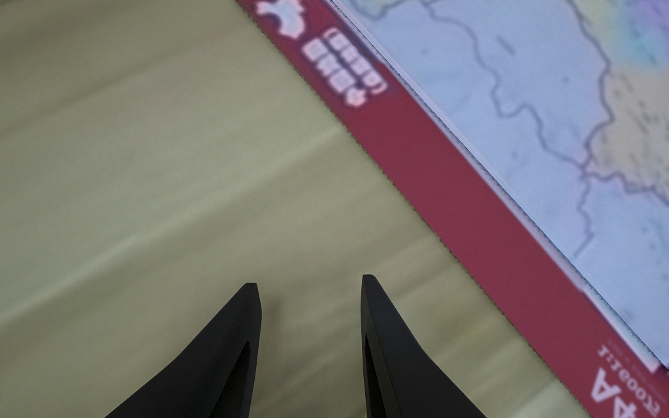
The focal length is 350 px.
Work out how far the spot at (338, 53) is from the camera's viewpoint. Roughly 165 millimeters from the viewpoint.
For this image, is the spot at (384, 98) less than 290 millimeters away from the camera? True or false? true
Distance between the spot at (338, 53) and the spot at (384, 98) please The distance is about 31 millimeters.
Distance of the spot at (535, 74) from the lens? 157 millimeters or so.
How far apart are the spot at (580, 193) and the spot at (645, 332) in real space, point to point? Roughly 63 millimeters.
which is deeper the spot at (645, 332) or the spot at (244, 313) The spot at (645, 332) is deeper.
Find the depth of the spot at (580, 193). Roughly 152 millimeters from the viewpoint.
I need the actual distance from the spot at (535, 74) to the spot at (438, 138), not the on-screen one. Roughly 51 millimeters.
